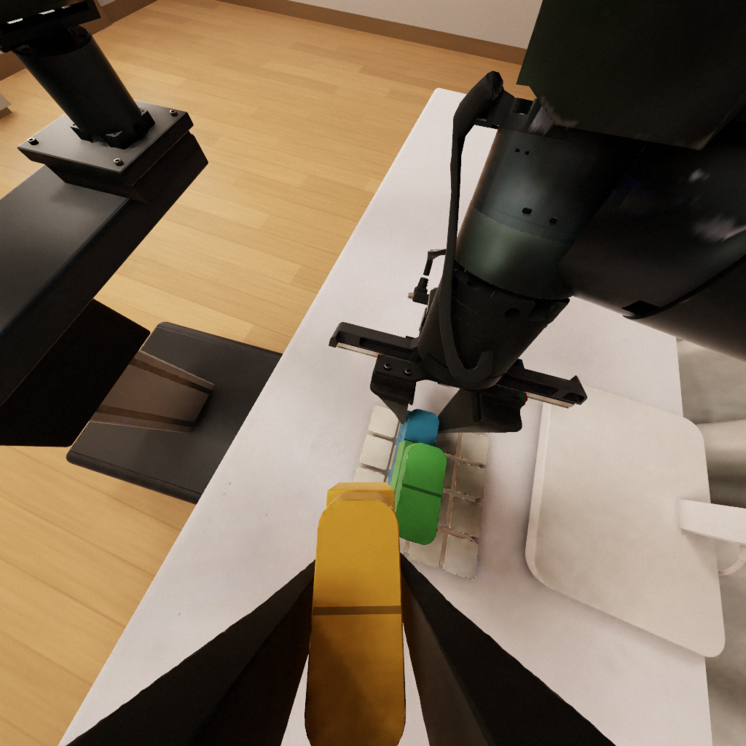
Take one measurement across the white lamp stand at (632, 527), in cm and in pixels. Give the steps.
Physical size ≈ 21.7 cm
Edges: (604, 612), (670, 413)
Size in the image = √((670 − 604)² + (612 − 413)²) = 210 px
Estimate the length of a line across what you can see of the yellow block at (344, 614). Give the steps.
Physical size ≈ 2.7 cm
Edges: (311, 614), (402, 614)
Size in the image = 402 − 311 = 91 px
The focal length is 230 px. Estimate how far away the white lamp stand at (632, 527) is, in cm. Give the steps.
Depth = focal length × physical size / size in the image = 230 × 21.7 / 210 = 23.8 cm
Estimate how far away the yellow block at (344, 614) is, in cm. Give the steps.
Depth = focal length × physical size / size in the image = 230 × 2.7 / 91 = 6.8 cm
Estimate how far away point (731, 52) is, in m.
0.035
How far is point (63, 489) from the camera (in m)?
0.885
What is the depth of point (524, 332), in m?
0.101
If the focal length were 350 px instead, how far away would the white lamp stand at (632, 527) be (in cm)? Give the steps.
Depth = focal length × physical size / size in the image = 350 × 21.7 / 210 = 36.2 cm
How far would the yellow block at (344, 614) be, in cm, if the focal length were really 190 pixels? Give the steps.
Depth = focal length × physical size / size in the image = 190 × 2.7 / 91 = 5.6 cm
